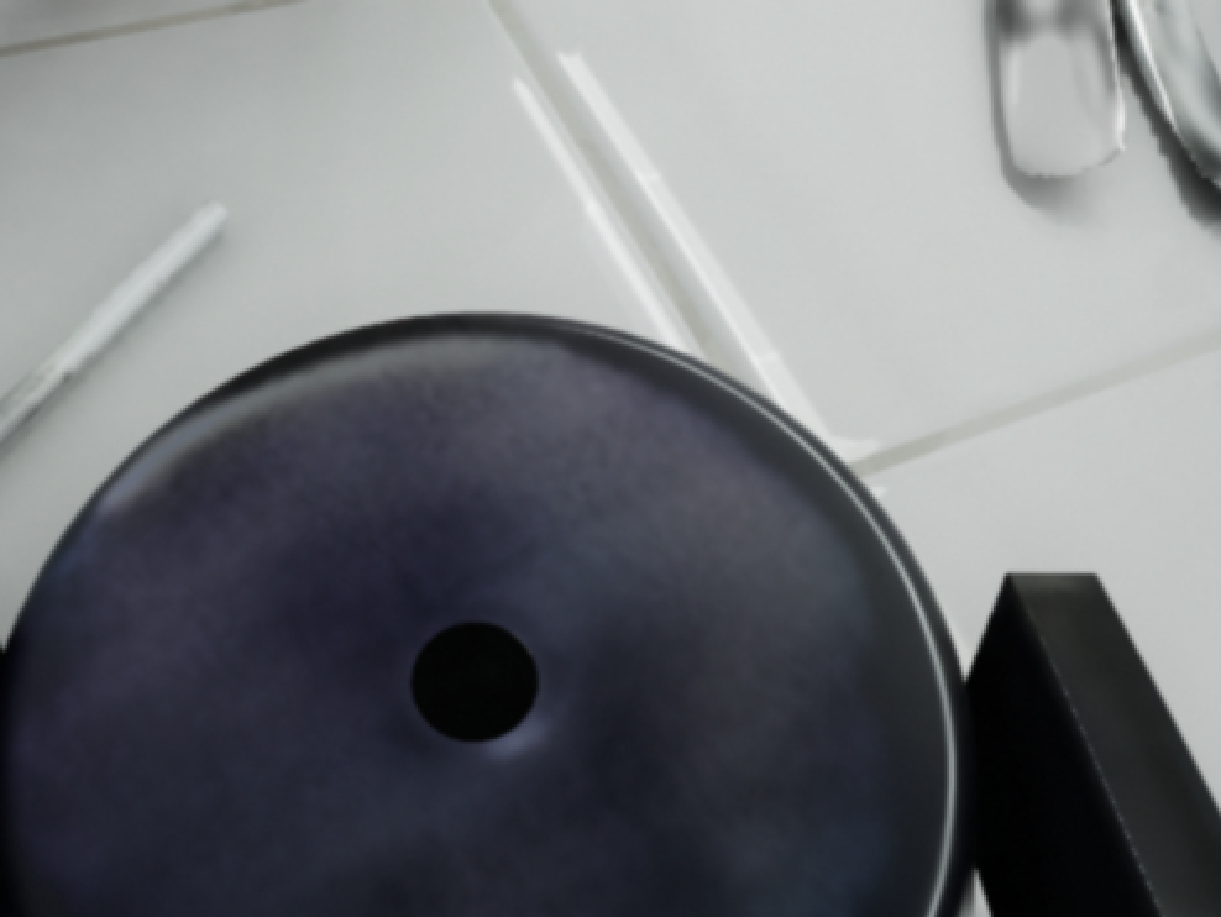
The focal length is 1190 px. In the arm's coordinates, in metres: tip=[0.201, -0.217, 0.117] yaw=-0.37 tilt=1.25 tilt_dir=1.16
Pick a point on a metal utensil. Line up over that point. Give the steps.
Metal utensil: pixel (1086, 109)
Going straight down, the gripper lands at: (466, 740)
Gap right in the image ~ 0.095 m
Gap up in the image ~ 0.104 m
Image right, in the arm's axes = (cos(yaw), sin(yaw)) = (cos(-0.37), sin(-0.37)) = (0.932, -0.362)
Image up, in the arm's axes = (-sin(yaw), cos(yaw)) = (0.362, 0.932)
Move = gap right * image right + gap up * image up = 0.095 * (0.932, -0.362) + 0.104 * (0.362, 0.932) = (0.126, 0.063) m
New position = tip + move = (0.201, -0.217) + (0.126, 0.063) = (0.327, -0.154) m
Length of the move = sqrt(0.126**2 + 0.063**2) = 0.141 m
Lined up before moving (within 0.02 m)? 0.141 >= 0.02, so no
